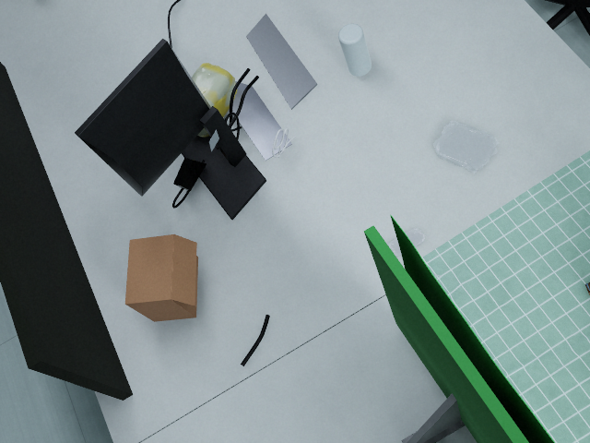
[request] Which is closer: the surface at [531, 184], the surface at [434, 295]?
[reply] The surface at [434, 295].
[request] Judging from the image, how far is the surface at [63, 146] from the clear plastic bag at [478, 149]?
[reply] 1.2 m.
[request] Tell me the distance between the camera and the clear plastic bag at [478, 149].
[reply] 1.8 m.
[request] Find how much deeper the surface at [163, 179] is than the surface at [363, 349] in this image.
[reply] 0.3 m.
